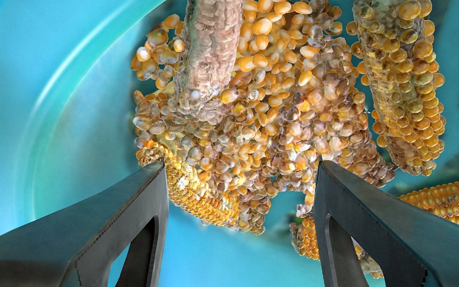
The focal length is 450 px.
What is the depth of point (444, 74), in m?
0.284
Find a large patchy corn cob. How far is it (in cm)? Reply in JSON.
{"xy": [407, 121], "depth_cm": 26.1}
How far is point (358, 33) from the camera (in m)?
0.246
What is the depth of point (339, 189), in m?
0.105
